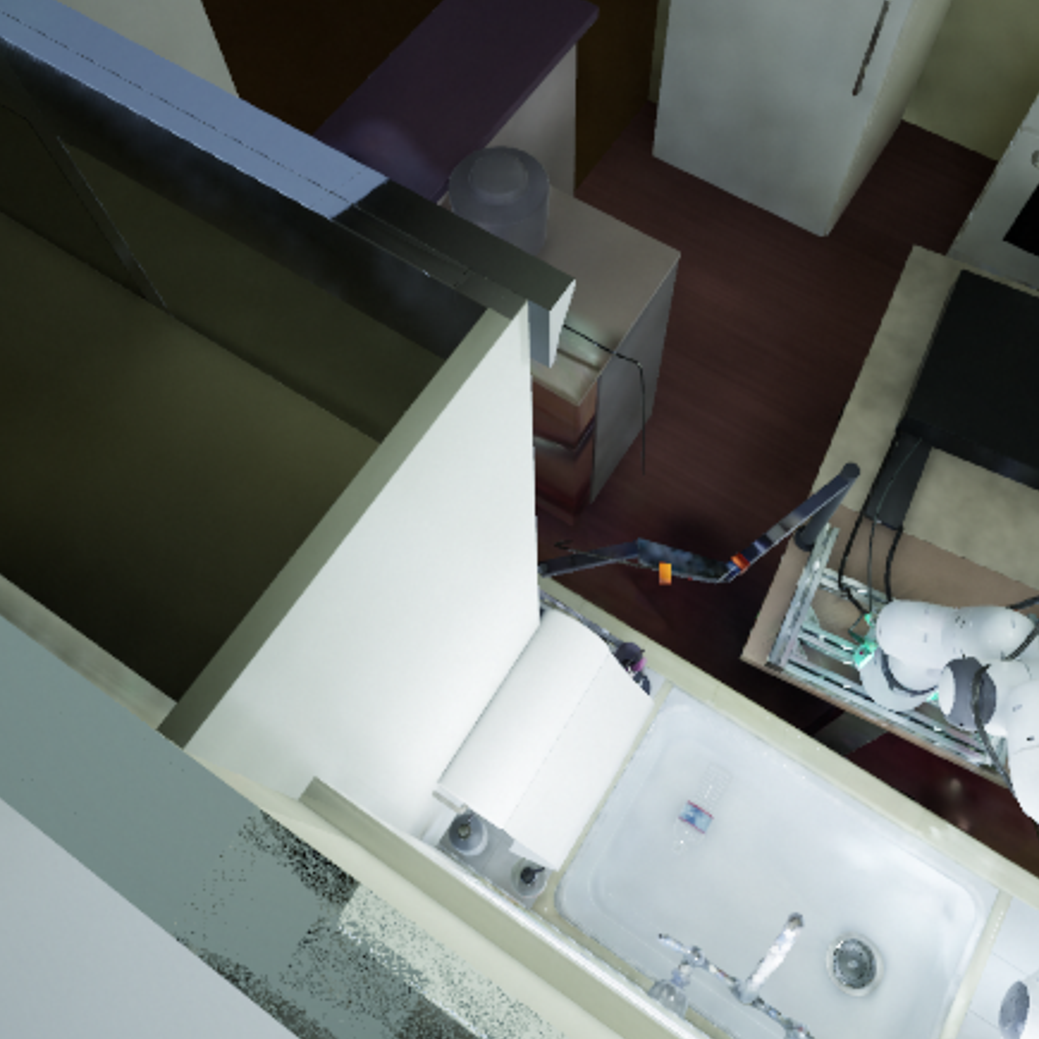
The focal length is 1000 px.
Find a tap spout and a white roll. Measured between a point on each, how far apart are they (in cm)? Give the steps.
Tap spout: at (777, 949), depth: about 167.3 cm
White roll: at (531, 734), depth: about 128.9 cm
Gap in the image plane: about 62.4 cm
Depth gap = 167.3 - 128.9 = 38.4 cm
Distance = sqrt(gap in the image plane^2 + depth gap^2) = sqrt(62.4^2 + 38.4^2) = 73.3 cm
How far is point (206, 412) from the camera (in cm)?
102.8
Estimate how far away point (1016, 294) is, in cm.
241.6
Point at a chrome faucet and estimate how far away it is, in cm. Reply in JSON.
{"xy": [674, 985], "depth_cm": 169.5}
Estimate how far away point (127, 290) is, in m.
1.091
